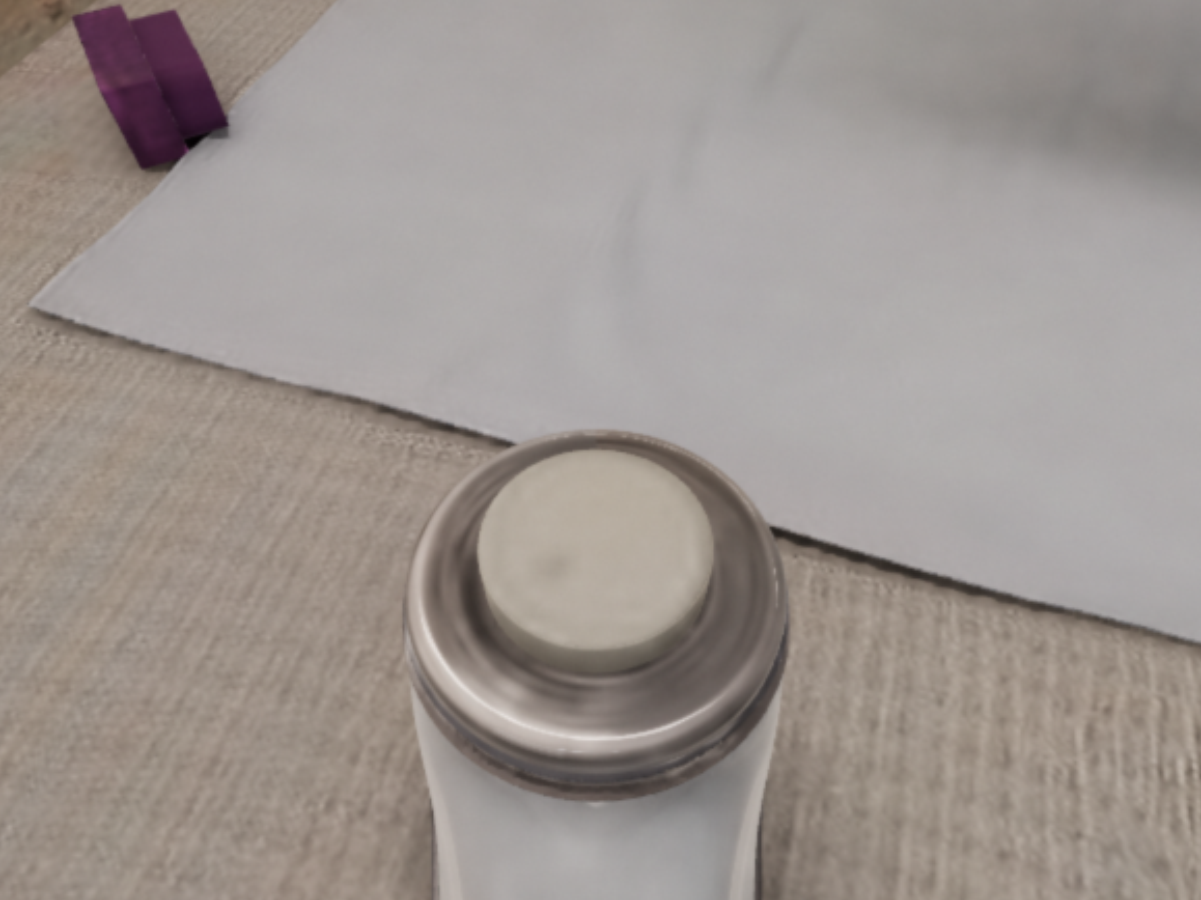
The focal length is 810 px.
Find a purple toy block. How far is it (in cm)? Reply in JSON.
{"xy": [140, 63], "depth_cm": 30.3}
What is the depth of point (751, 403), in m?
0.251
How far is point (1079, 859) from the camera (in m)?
0.184
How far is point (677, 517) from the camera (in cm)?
10.5
